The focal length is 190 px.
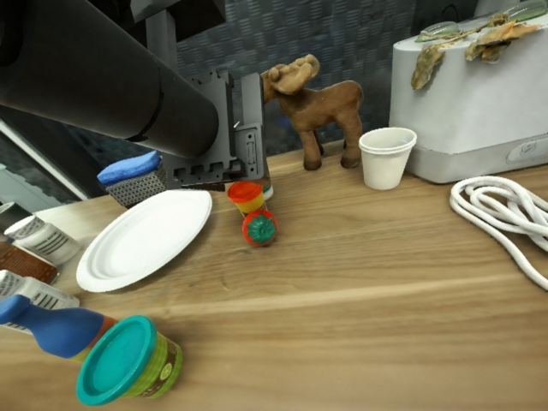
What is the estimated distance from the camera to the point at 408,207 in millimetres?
229

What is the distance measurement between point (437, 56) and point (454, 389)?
0.862 ft

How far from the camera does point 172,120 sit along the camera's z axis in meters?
0.120

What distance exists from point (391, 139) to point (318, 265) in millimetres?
198

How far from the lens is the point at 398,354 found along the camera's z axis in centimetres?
13.6

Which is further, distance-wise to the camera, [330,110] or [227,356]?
[330,110]

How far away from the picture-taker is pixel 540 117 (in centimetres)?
18.4

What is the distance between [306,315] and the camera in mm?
170

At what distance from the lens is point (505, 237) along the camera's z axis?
0.556 ft

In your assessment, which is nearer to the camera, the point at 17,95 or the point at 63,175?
the point at 17,95

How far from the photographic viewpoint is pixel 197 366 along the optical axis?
16.3 cm

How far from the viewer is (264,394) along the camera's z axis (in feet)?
0.455

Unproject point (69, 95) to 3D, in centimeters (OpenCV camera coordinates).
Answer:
(-8.6, -4.6, 7.9)

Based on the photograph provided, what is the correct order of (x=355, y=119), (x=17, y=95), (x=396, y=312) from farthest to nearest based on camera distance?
(x=355, y=119) → (x=396, y=312) → (x=17, y=95)

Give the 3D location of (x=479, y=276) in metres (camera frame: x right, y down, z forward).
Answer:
(0.172, 0.060, 0.158)

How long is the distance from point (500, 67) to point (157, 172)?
0.493 meters
